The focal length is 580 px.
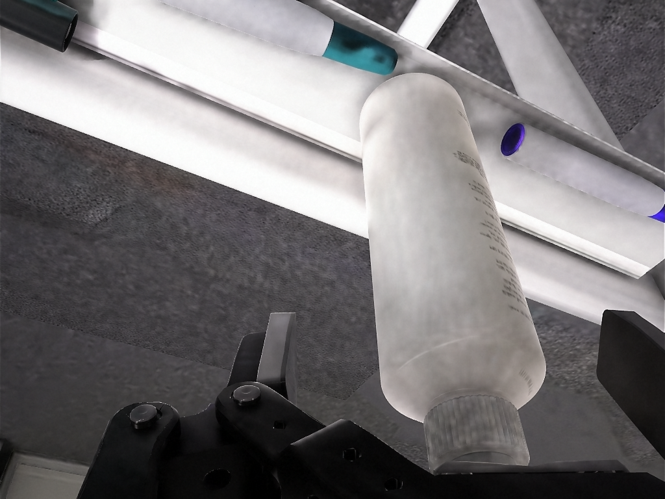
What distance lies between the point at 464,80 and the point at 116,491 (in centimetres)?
22.0

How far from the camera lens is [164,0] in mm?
216

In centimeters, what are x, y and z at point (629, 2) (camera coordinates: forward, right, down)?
(101.5, 51.8, -43.1)

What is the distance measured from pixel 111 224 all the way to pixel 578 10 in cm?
108.2

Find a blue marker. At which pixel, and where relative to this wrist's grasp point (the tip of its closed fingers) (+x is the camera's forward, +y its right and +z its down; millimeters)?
[586,179], offset (108, 89, -54)

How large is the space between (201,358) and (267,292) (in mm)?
386

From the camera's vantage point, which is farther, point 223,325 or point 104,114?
point 223,325

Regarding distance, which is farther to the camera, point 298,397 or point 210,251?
point 298,397

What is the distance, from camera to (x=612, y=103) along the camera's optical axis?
1.161m

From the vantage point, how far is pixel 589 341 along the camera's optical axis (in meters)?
1.751

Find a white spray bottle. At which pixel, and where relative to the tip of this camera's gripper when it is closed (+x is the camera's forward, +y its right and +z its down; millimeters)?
(447, 344), offset (-15, -2, 5)

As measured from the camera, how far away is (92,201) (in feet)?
4.353

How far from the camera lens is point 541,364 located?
16.3cm

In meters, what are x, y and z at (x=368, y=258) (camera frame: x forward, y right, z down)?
(1.476, 0.091, 0.024)

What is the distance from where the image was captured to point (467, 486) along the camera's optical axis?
9.0 cm

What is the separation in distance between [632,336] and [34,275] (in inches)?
63.06

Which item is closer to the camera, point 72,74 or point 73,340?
point 72,74

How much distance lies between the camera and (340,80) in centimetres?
25.8

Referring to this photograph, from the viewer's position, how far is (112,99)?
0.241 meters
